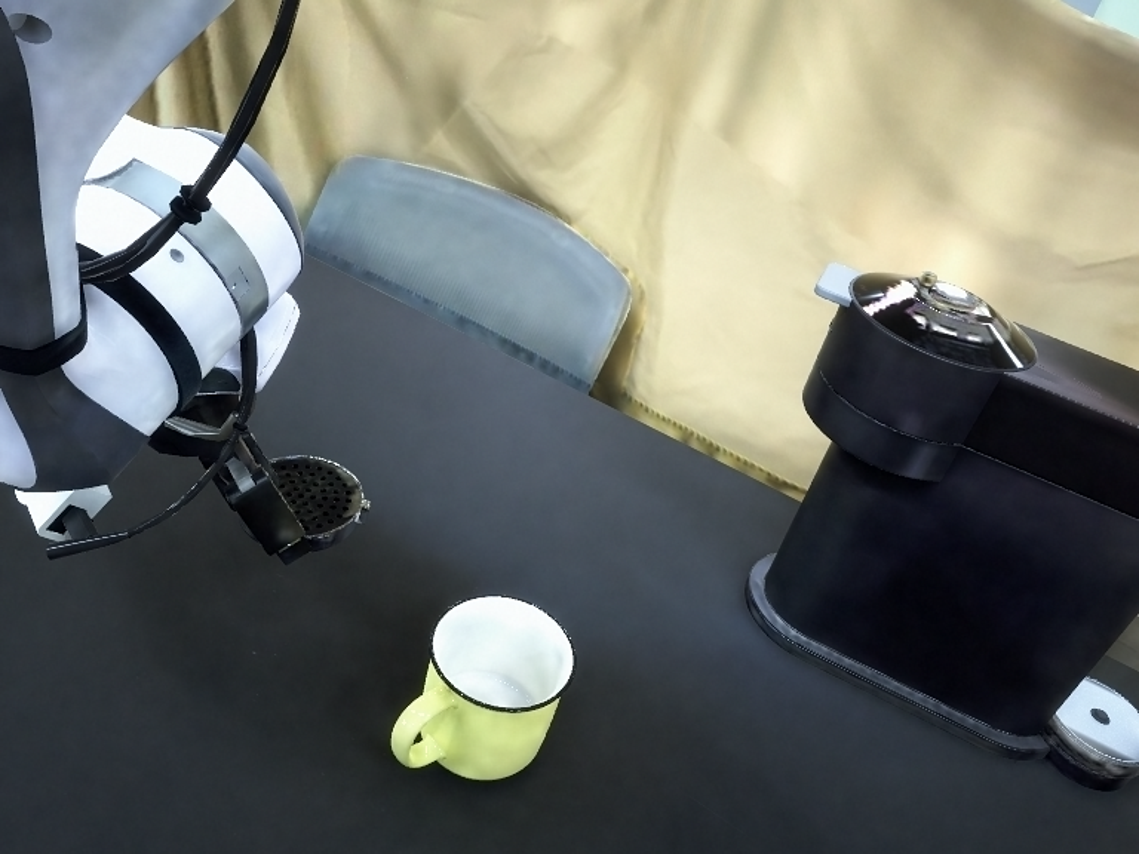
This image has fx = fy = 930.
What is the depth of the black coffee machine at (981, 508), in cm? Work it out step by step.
Actual span ≈ 32.2 cm
Edges: (931, 723), (1024, 326)
Span in pixels = sqrt((1024 - 931)^2 + (723 - 326)^2) = 408 px
Distance from the camera = focal length * actual span / span in pixels = 930 * 32.2 / 408 = 73.4 cm
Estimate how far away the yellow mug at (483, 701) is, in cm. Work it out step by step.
Actual span ≈ 11.9 cm
Edges: (456, 773), (523, 599)
Span in pixels = sqrt((523 - 456)^2 + (773 - 599)^2) = 186 px
Distance from the camera = focal length * actual span / span in pixels = 930 * 11.9 / 186 = 59.5 cm
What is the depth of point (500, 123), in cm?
120.5
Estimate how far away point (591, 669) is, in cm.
71.6
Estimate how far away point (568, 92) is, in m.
1.144
